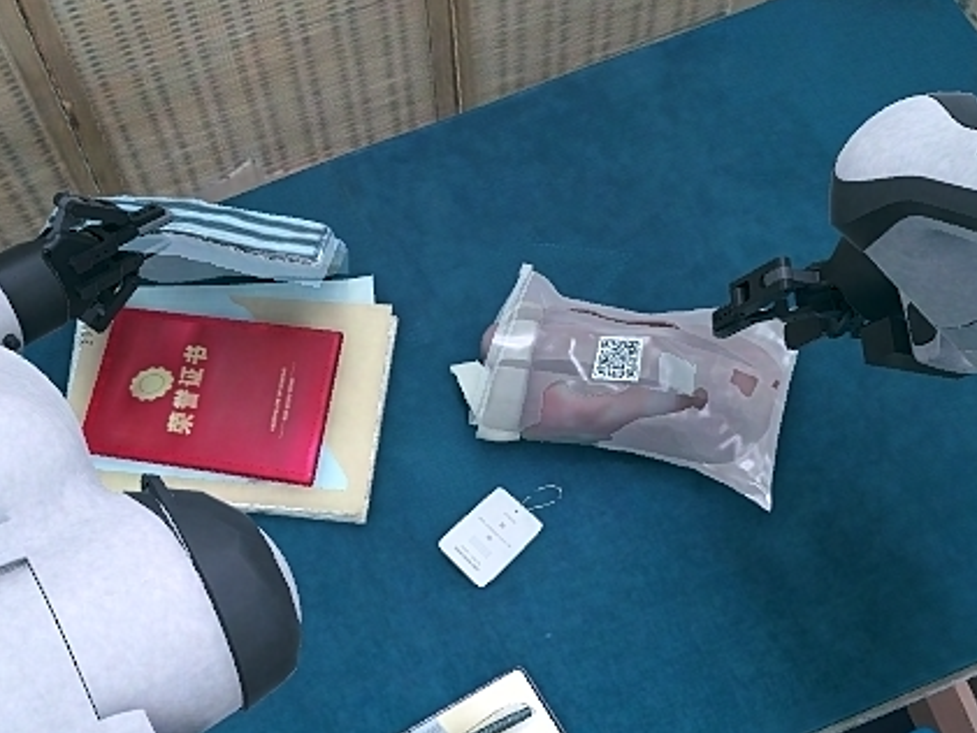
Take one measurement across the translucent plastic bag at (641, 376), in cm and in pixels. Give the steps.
Physical span ≈ 26.2 cm
Edge pixels: (494, 335), (781, 416)
Span in the image = √((781 − 494)² + (416 − 335)²) = 298 px
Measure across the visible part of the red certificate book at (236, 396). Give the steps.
Physical span ≈ 22.4 cm
Edge pixels: (97, 375), (329, 410)
Span in the image = √((329 − 97)² + (410 − 375)²) = 235 px
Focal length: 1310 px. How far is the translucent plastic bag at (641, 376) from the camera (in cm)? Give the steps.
Depth = focal length × physical span ÷ span in the image = 1310 × 26.2 ÷ 298 = 115.2 cm
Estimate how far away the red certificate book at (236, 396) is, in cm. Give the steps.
Depth = focal length × physical span ÷ span in the image = 1310 × 22.4 ÷ 235 = 124.9 cm
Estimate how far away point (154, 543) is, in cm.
58.8
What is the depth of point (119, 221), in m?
1.071
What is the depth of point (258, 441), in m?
1.192
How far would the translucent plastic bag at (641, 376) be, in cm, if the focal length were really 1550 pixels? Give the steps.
Depth = focal length × physical span ÷ span in the image = 1550 × 26.2 ÷ 298 = 136.3 cm
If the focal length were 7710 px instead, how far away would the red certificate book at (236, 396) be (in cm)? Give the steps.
Depth = focal length × physical span ÷ span in the image = 7710 × 22.4 ÷ 235 = 734.9 cm
